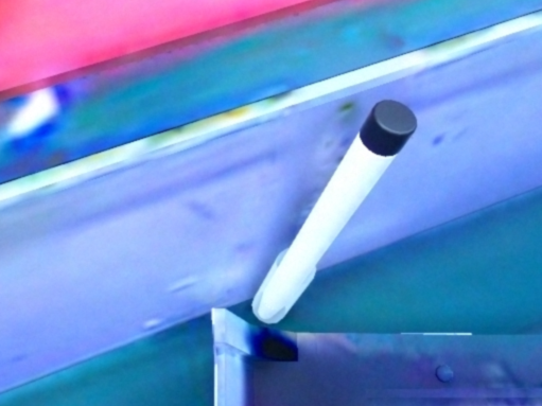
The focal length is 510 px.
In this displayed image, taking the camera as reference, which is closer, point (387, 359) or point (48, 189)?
point (48, 189)

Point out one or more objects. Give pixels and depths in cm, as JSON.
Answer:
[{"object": "white marker pen", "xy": [381, 134], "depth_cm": 11.1}]

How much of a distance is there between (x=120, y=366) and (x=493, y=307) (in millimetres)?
157

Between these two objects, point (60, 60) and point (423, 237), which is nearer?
point (60, 60)

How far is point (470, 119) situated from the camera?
6.81 inches

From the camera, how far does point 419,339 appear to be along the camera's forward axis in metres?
0.183

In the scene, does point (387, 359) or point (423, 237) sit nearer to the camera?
point (387, 359)

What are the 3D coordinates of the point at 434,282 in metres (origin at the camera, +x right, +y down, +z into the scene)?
(0.069, 0.035, 0.226)

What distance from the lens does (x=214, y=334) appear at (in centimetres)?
14.2

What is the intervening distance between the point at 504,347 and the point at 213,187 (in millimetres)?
120

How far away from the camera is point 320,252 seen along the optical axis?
0.155 metres

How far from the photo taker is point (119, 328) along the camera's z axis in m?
0.188

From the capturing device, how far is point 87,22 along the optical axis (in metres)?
0.130

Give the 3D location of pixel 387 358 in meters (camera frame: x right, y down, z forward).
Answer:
(0.039, 0.054, 0.178)

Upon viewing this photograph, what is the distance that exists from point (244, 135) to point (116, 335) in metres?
0.106

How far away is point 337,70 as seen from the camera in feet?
0.435

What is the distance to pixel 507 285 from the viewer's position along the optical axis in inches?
8.99

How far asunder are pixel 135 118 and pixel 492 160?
0.474ft
